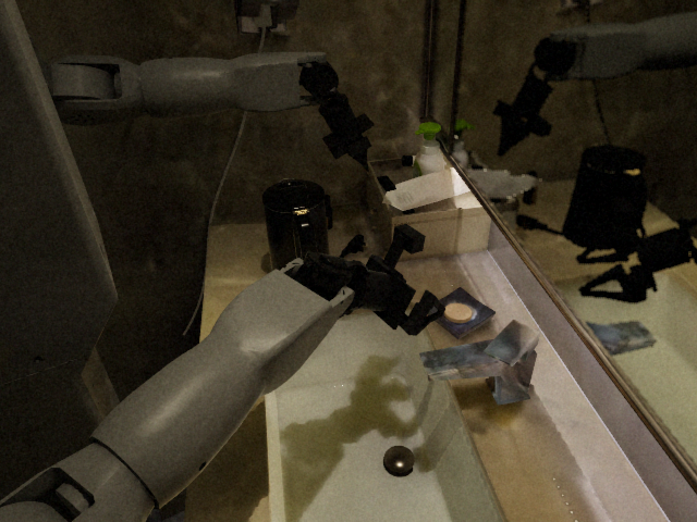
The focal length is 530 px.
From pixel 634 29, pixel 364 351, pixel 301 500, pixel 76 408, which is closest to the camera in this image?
pixel 634 29

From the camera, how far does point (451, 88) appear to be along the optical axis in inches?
39.91

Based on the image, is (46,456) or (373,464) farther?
(373,464)

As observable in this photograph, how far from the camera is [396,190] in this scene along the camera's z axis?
1025mm

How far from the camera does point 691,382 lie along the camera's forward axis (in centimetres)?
47.3

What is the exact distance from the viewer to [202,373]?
0.528m

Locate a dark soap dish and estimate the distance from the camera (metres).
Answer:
(485, 314), 0.927 metres

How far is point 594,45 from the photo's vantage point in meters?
0.548

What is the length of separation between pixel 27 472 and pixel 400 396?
24.31 inches

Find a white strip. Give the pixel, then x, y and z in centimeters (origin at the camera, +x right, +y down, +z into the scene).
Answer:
(448, 185), at (20.2, -15.3, 107.5)

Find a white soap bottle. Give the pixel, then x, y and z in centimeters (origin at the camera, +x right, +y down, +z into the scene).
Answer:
(427, 163), at (15.8, -19.5, 106.5)

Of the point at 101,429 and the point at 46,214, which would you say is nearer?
the point at 46,214

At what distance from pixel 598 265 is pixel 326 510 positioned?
546 millimetres

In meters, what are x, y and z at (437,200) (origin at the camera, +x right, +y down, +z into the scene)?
(0.177, -0.120, 1.060)

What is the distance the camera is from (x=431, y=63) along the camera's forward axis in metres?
1.112

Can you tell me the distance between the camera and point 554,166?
0.655 meters

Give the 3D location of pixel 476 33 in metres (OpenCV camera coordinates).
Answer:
(0.202, -0.360, 0.839)

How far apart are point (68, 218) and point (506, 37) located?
60.6 centimetres

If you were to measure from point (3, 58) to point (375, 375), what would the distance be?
2.651ft

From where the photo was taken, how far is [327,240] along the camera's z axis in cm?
102.0
